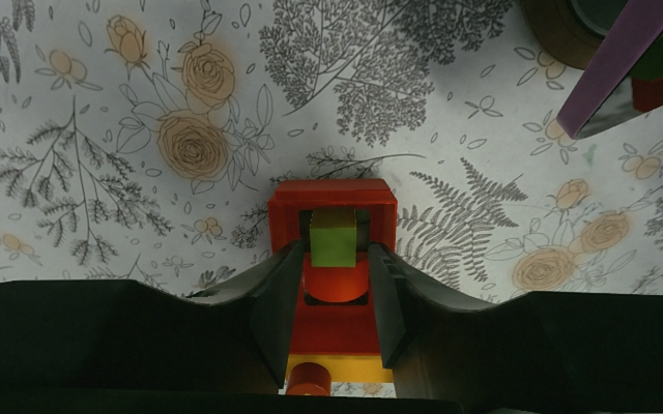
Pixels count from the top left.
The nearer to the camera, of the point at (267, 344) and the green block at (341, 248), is the point at (267, 344).
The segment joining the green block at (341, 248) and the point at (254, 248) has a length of 6.9cm.
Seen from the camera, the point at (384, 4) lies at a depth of 12.1cm.
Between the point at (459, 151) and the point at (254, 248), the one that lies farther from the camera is the point at (254, 248).
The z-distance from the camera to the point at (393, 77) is 13.4cm.
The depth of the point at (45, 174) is 16.4cm.
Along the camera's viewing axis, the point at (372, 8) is 12.2cm out.
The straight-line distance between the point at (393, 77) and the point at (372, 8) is 3.0cm.
